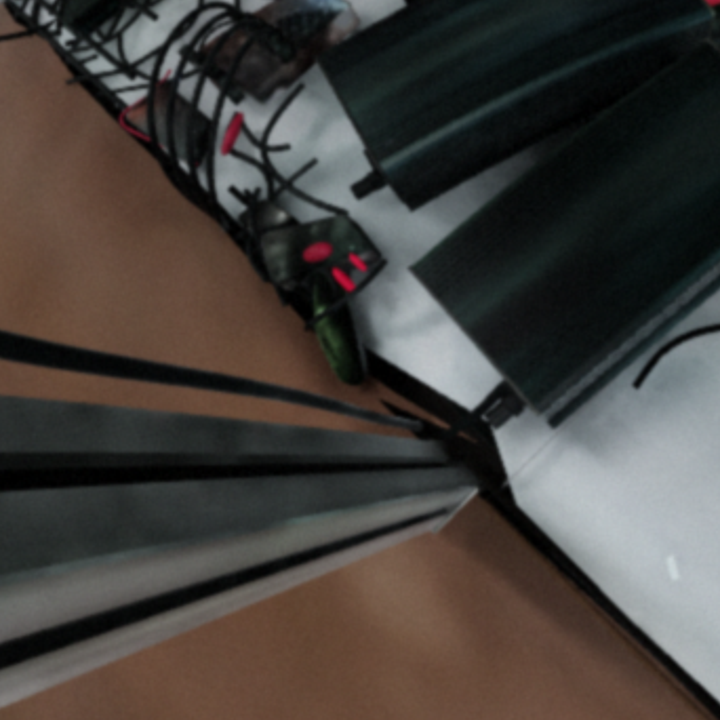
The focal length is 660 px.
Query: Between pixel (93, 630) and pixel (643, 224), how far is it?
[A] 19.7 inches [B] 13.1 inches
Result: B
Query: Between pixel (405, 636) and pixel (504, 660), how far is it?
[A] 1.5 inches [B] 2.6 inches
Result: B
Query: Between pixel (365, 375) and pixel (445, 655), how far is it?
[A] 15.9 inches [B] 7.4 inches [C] 10.9 inches
Result: B
Query: Which lies at the greater depth: pixel (365, 375) or pixel (93, 630)?
[A] pixel (365, 375) [B] pixel (93, 630)
Result: A
Query: Where along the depth axis is pixel (643, 224), counting from the camera?
[A] 13.4 inches [B] 25.3 inches [C] 47.7 inches
Result: A
Query: please estimate depth for pixel (504, 660)
[A] 14.8 inches [B] 9.0 inches
Result: A
Query: Is the camera more than 30 inches away from pixel (445, 655)?
[A] Yes [B] No
Result: B
Query: Please report the distance between the lens and pixel (571, 436).
[A] 26.7 inches [B] 46.5 inches [C] 15.4 inches
Result: C
